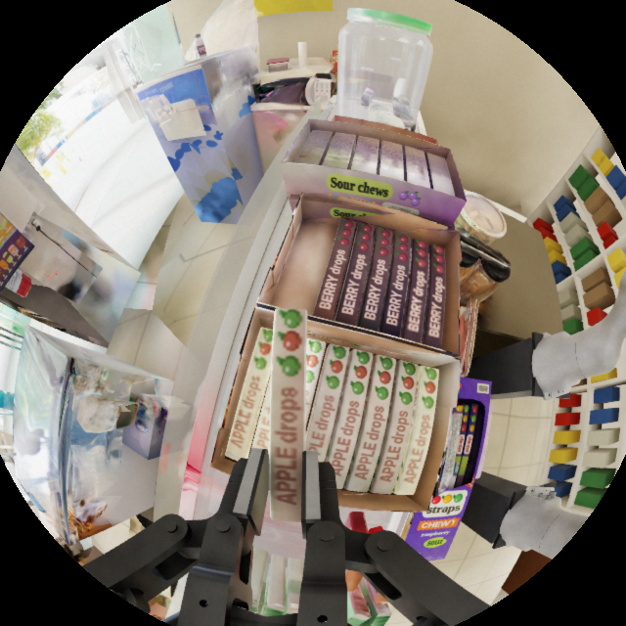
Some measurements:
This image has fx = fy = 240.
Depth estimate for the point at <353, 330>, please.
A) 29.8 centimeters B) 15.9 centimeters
B)
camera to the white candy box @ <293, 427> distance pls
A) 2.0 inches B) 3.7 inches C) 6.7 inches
B)
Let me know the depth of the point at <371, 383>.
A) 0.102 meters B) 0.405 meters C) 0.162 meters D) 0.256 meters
C)
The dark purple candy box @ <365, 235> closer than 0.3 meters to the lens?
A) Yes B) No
A)
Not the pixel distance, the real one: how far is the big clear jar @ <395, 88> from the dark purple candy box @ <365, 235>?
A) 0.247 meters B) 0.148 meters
A)
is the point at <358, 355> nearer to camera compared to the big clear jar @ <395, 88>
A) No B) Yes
B)
